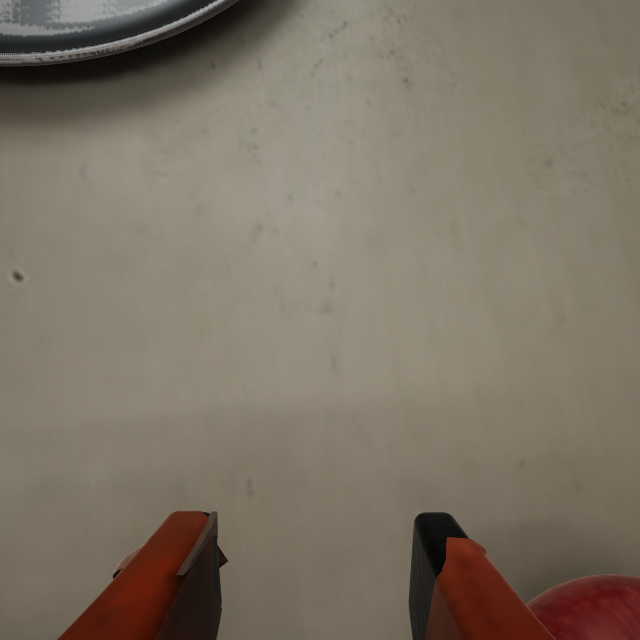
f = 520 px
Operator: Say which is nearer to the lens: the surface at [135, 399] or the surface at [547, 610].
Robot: surface at [547, 610]
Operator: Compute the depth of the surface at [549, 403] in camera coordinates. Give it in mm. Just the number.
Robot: 198
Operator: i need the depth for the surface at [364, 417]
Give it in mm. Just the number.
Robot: 187
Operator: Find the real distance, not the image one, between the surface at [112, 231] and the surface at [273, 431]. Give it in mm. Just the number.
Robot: 91
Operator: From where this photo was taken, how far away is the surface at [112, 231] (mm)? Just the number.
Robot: 186
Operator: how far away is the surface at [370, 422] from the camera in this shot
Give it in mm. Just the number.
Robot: 187
